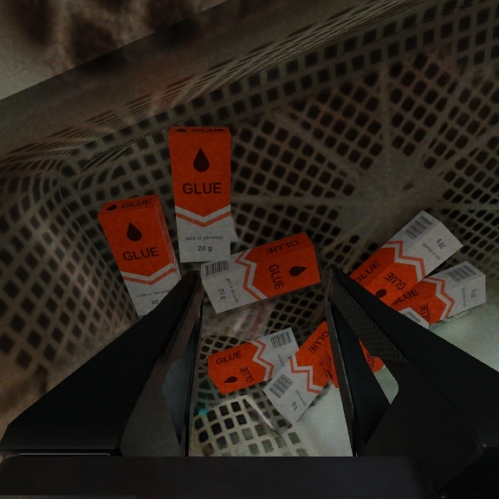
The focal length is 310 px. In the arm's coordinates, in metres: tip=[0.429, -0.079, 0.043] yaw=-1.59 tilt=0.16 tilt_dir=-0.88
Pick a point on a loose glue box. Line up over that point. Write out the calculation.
Loose glue box: pixel (209, 175)
Where the gripper would land: (236, 187)
Offset right in the picture ≈ -0.019 m
Offset up in the picture ≈ 0.018 m
Picture right, in the arm's axes = (cos(yaw), sin(yaw)) = (cos(-1.59), sin(-1.59)) = (-0.019, -1.000)
Picture up, in the arm's axes = (-sin(yaw), cos(yaw)) = (1.000, -0.019)
Move = offset right × picture right + offset up × picture up = -0.019 × (-0.019, -1.000) + 0.018 × (1.000, -0.019) = (0.018, 0.019) m
Target = tip + move = (0.429, -0.079) + (0.018, 0.019) = (0.447, -0.060) m
Length of the move = √(0.018² + 0.019²) = 0.026 m
Lined up before moving (within 0.02 m)? 0.026 ≥ 0.02, so no
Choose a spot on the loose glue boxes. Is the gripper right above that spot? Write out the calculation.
Loose glue boxes: pixel (384, 276)
Where the gripper would land: (236, 187)
Offset right in the picture ≈ 0.124 m
Offset up in the picture ≈ -0.077 m
Picture right, in the arm's axes = (cos(yaw), sin(yaw)) = (cos(-1.59), sin(-1.59)) = (-0.019, -1.000)
Picture up, in the arm's axes = (-sin(yaw), cos(yaw)) = (1.000, -0.019)
Move = offset right × picture right + offset up × picture up = 0.124 × (-0.019, -1.000) + (-0.077) × (1.000, -0.019) = (-0.079, -0.123) m
Target = tip + move = (0.429, -0.079) + (-0.079, -0.123) = (0.350, -0.202) m
Length of the move = √((-0.079)² + (-0.123)²) = 0.146 m
Lined up (within 0.02 m)? 0.146 ≥ 0.02, so no
